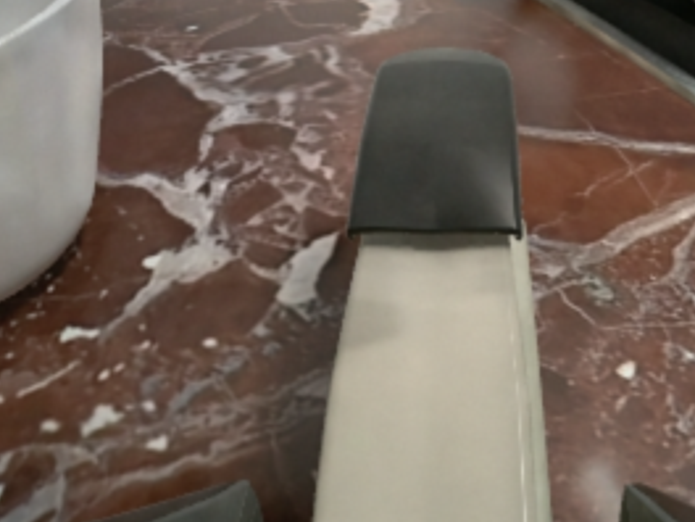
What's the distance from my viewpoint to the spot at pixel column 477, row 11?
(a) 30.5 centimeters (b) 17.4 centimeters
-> a
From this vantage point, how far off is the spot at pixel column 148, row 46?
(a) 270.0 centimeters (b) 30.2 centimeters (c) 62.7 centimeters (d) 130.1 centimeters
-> b
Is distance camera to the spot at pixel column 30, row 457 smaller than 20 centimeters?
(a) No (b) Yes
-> b
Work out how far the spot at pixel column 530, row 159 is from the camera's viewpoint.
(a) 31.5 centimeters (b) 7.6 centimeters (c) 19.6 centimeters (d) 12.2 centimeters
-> c
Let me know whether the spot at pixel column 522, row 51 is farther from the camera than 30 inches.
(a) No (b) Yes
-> a
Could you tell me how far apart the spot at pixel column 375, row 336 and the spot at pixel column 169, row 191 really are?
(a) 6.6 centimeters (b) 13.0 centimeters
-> b
